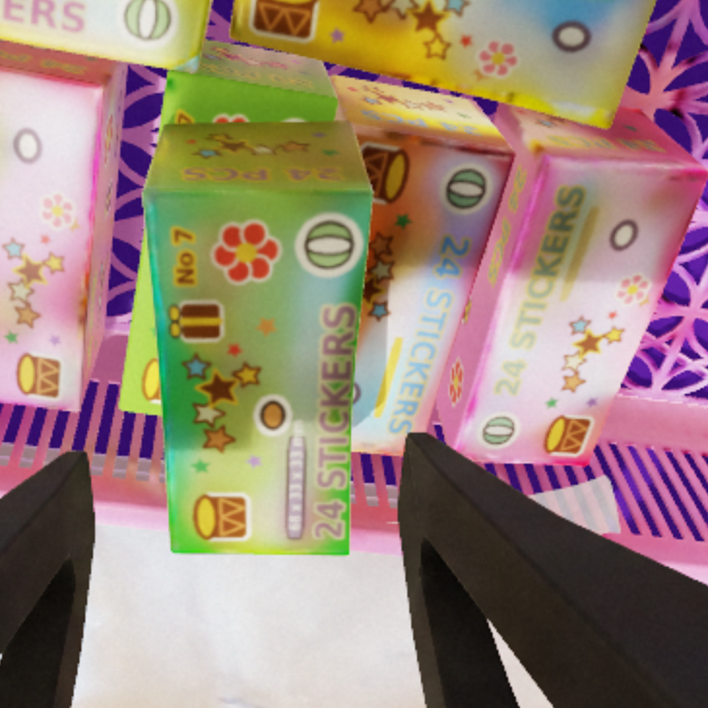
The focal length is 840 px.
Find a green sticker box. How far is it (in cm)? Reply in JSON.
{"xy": [218, 235], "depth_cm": 11.5}
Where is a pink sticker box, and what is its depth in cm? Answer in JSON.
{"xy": [4, 127], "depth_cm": 13.9}
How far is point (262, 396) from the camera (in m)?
0.128
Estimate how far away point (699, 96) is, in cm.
16.9
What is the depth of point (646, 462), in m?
0.199
